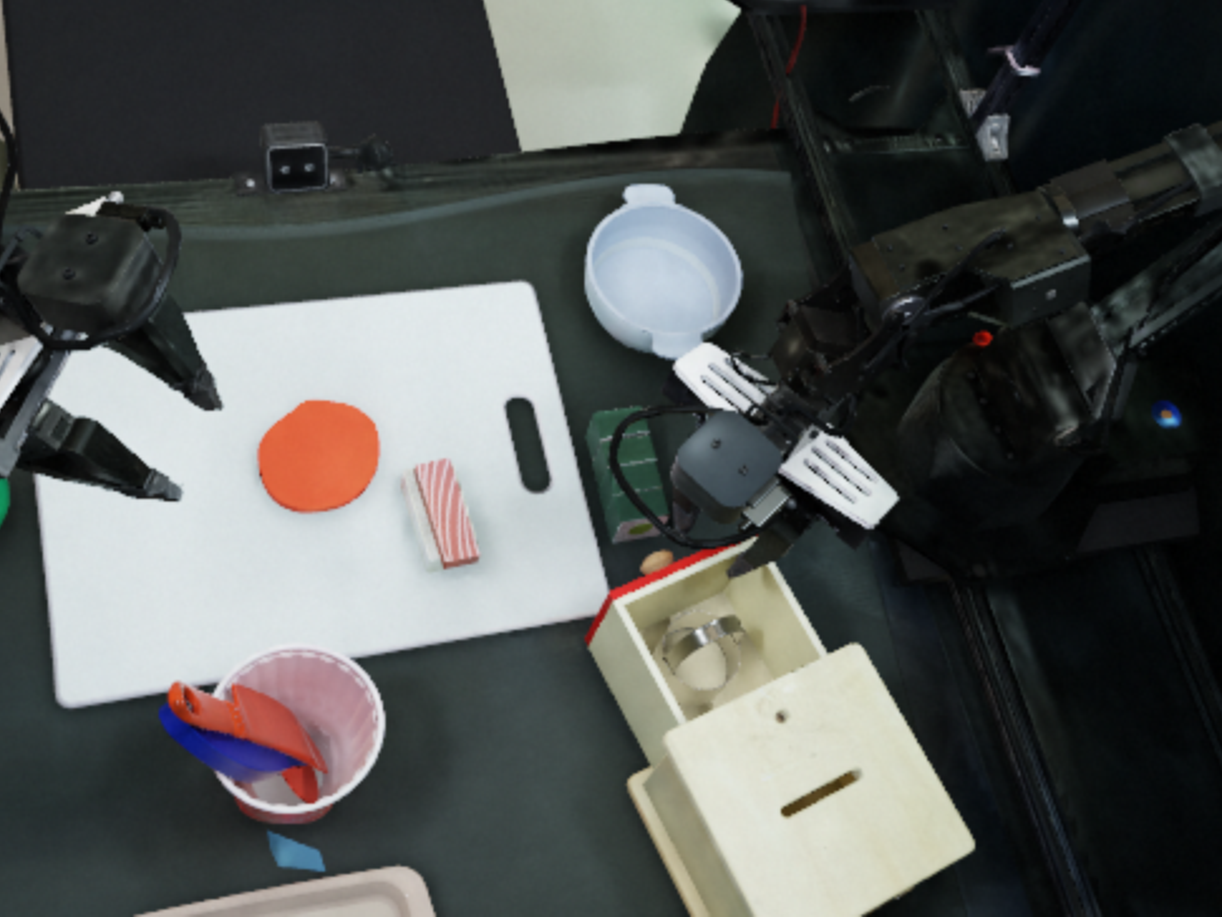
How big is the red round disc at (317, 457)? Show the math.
Real span ≈ 8.2 cm
Edge pixels: (257, 457), (379, 457)
Apparent span = 379 − 257 = 122 px
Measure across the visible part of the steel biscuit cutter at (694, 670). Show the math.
Real span ≈ 6.4 cm
Edge pixels: (692, 705), (700, 612)
Apparent span = √((700 − 692)² + (705 − 612)²) = 93 px
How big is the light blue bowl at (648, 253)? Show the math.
Real span ≈ 12.1 cm
Edge pixels: (597, 228), (720, 325)
Apparent span = √((720 − 597)² + (325 − 228)²) = 157 px
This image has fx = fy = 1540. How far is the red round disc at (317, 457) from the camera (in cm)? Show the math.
Depth = focal length × real span / apparent span = 1540 × 8.2 / 122 = 103.5 cm
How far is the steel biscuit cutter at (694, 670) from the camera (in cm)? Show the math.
Depth = focal length × real span / apparent span = 1540 × 6.4 / 93 = 106.0 cm
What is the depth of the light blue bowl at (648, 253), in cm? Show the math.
Depth = focal length × real span / apparent span = 1540 × 12.1 / 157 = 118.7 cm
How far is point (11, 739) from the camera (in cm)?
94.4
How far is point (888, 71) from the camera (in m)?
1.630
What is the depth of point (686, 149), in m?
1.300
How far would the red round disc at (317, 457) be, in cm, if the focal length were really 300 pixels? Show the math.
Depth = focal length × real span / apparent span = 300 × 8.2 / 122 = 20.2 cm
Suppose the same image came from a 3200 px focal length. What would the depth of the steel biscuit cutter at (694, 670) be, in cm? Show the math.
Depth = focal length × real span / apparent span = 3200 × 6.4 / 93 = 220.2 cm
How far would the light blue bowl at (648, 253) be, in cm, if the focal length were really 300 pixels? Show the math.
Depth = focal length × real span / apparent span = 300 × 12.1 / 157 = 23.1 cm
